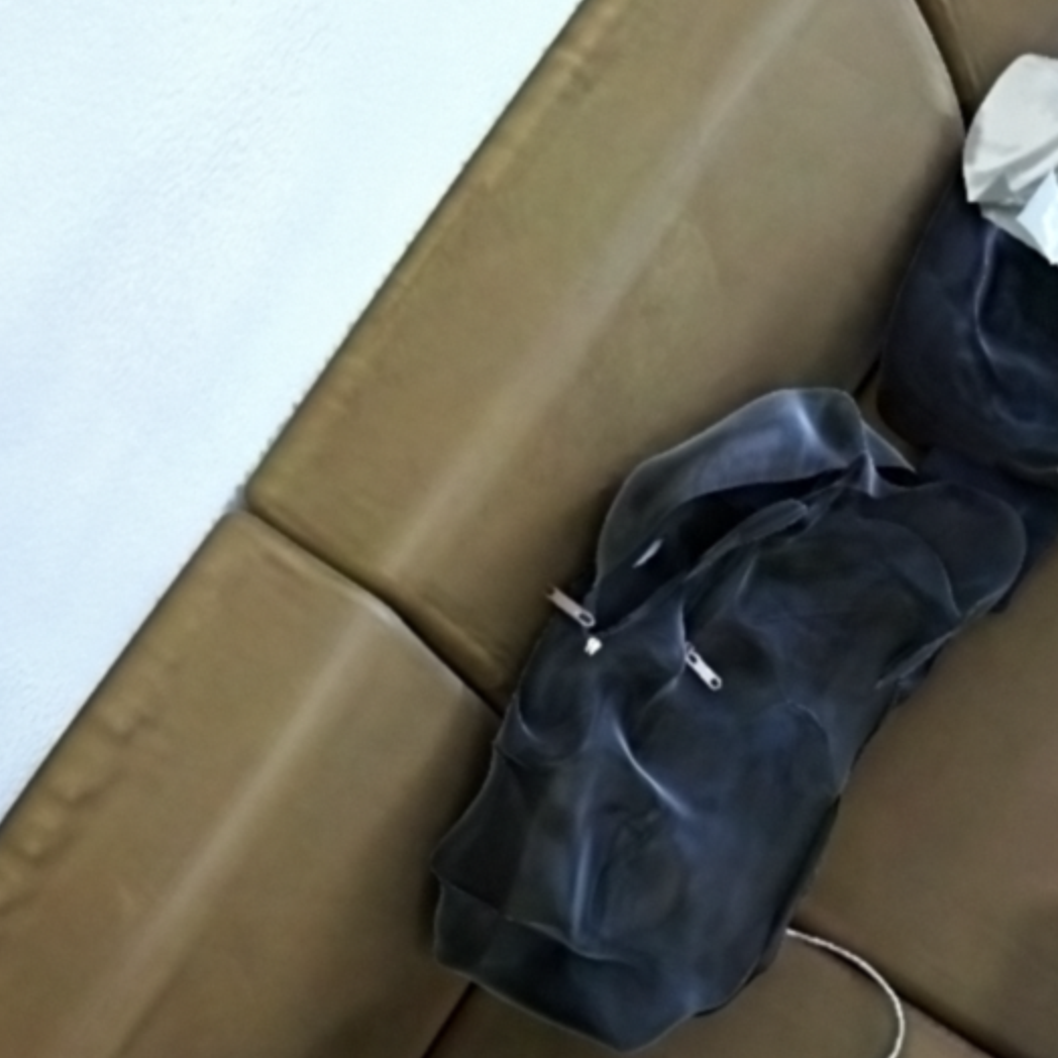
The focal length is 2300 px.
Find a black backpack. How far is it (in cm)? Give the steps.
Pixel: (709, 586)
Edges: (513, 1005), (875, 432)
Size in pixels = sqrt((875 - 513)^2 + (1005 - 432)^2) = 678 px
True size ≈ 48.1 cm
Depth = focal length * true size / size in pixels = 2300 * 48.1 / 678 = 163.2 cm
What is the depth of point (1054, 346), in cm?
181.4
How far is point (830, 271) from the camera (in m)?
1.71
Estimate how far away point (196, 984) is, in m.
1.47
